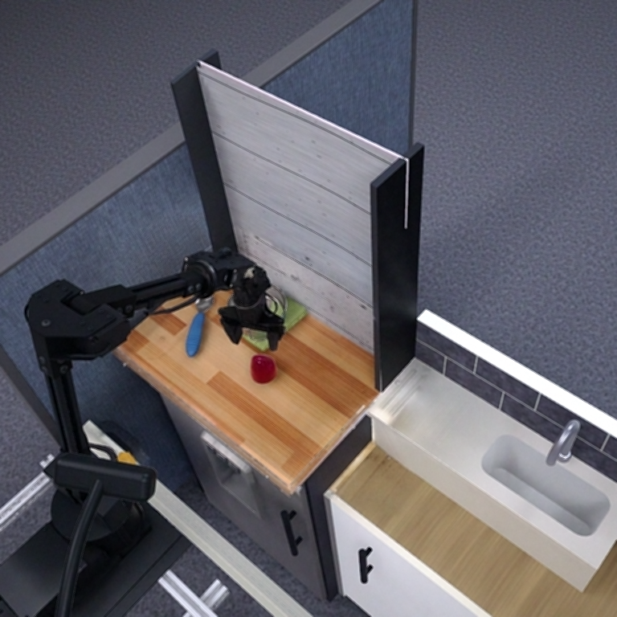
- the cupboard door at pixel (388, 582) depth estimate: 3.9 feet.
- nearer to lens (the surface at (206, 70) / the spoon at pixel (194, 330)): The surface at (206, 70).
- larger camera distance the surface at (270, 391) or the surface at (47, 150): The surface at (47, 150).
- the surface at (527, 143) distance from viewpoint: 7.6 feet.
- the cupboard door at pixel (388, 582) → the spoon at pixel (194, 330) length: 1.7 feet.
- the surface at (206, 458) observed depth: 4.4 feet.
